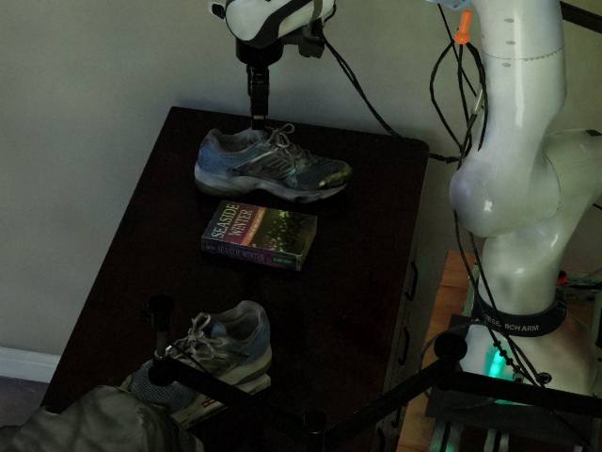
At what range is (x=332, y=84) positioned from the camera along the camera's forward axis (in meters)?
2.944

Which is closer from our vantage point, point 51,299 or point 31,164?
point 31,164

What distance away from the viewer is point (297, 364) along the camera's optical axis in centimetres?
242.9

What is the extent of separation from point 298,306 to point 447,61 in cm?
60.4

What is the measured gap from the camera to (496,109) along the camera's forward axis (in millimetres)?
2118

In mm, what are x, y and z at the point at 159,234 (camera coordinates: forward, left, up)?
(2663, 235, -15)

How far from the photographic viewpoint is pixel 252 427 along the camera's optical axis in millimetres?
2320

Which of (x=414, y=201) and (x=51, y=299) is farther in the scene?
(x=51, y=299)

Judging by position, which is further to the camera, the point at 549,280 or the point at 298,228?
the point at 298,228

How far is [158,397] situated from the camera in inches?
89.03

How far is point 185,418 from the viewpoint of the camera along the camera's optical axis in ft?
7.538

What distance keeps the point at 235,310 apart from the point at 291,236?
296 mm

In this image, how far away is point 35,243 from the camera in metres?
3.286

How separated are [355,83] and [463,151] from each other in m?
0.384

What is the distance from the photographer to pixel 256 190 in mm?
2771

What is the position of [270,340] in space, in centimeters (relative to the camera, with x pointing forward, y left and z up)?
(247.0, 4.7, -17.6)

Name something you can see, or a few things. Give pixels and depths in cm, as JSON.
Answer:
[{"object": "grey shoe", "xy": [268, 155], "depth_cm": 270.7}, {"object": "book", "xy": [234, 235], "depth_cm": 262.2}]

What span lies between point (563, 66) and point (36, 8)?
1.199m
